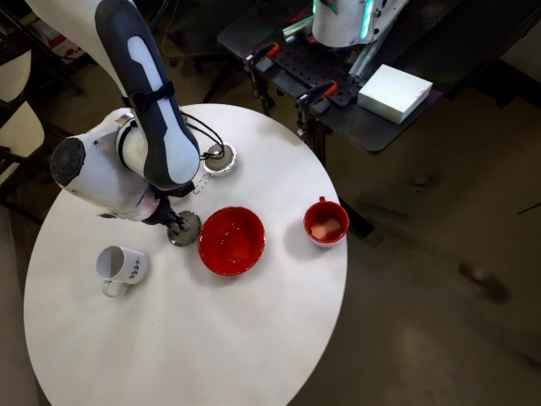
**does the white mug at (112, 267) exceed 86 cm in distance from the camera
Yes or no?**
no

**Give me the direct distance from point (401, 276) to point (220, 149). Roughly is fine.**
around 101 cm

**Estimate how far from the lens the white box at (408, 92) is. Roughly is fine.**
around 56 cm

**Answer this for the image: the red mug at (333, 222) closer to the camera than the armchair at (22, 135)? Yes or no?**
yes

